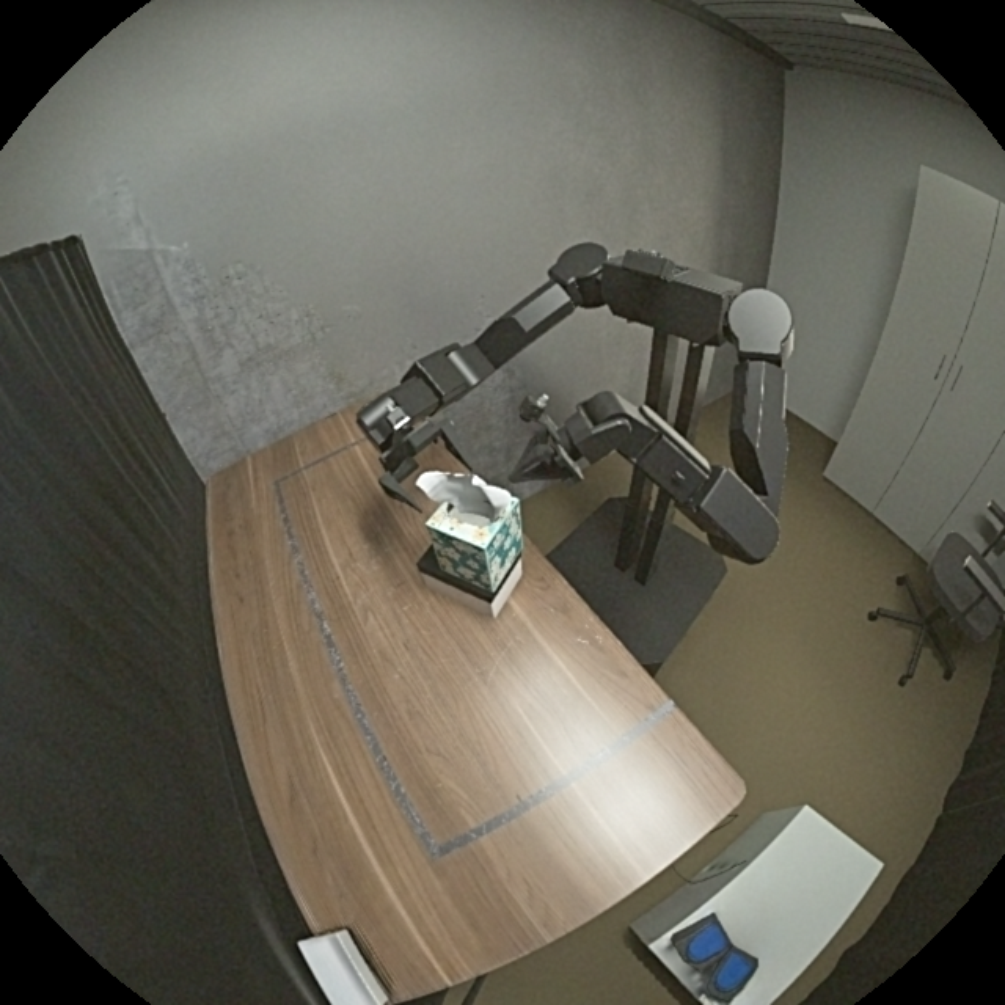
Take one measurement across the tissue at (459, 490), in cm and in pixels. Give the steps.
Actual span ≈ 13.3 cm
Edges: (425, 474), (503, 511)
Apparent span = √((503 - 425)² + (511 - 474)²) = 86 px
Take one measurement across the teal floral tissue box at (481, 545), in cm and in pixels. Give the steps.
Actual span ≈ 15.7 cm
Edges: (434, 550), (522, 542)
Apparent span = √((522 - 434)² + (550 - 542)²) = 88 px
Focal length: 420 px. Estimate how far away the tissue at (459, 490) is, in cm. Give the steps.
Depth = focal length × actual span / apparent span = 420 × 13.3 / 86 = 65.0 cm
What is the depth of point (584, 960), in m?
0.759
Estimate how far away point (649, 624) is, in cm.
137.6
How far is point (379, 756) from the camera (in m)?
0.603
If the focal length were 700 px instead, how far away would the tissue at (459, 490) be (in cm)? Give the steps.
Depth = focal length × actual span / apparent span = 700 × 13.3 / 86 = 108.3 cm
